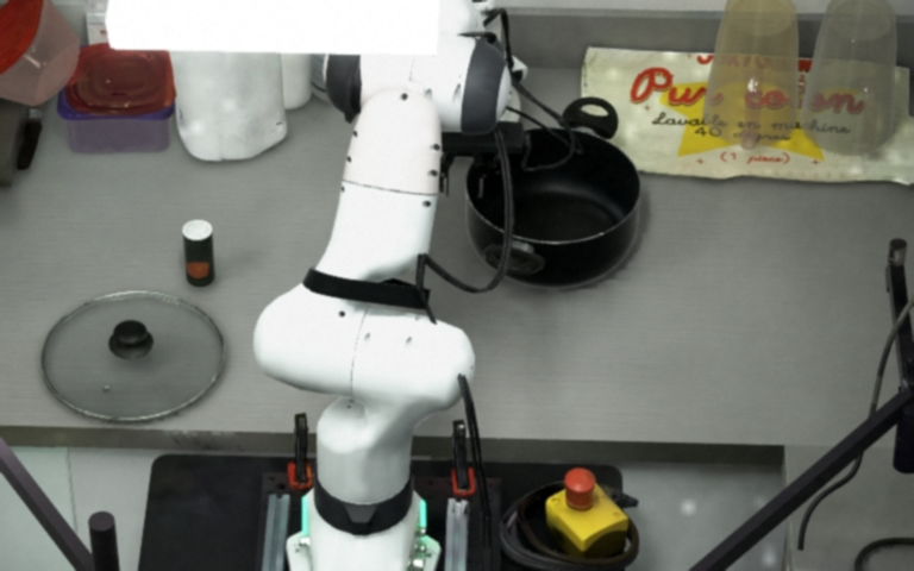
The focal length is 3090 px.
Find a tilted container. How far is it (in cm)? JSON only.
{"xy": [51, 66], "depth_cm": 435.5}
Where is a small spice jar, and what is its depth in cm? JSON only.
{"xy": [195, 277], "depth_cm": 420.6}
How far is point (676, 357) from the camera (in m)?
4.125
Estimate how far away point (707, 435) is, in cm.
401.9
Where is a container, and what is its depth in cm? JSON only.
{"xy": [95, 131], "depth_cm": 439.1}
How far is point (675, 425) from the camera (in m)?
4.033
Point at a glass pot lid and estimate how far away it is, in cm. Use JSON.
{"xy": [123, 343], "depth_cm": 406.6}
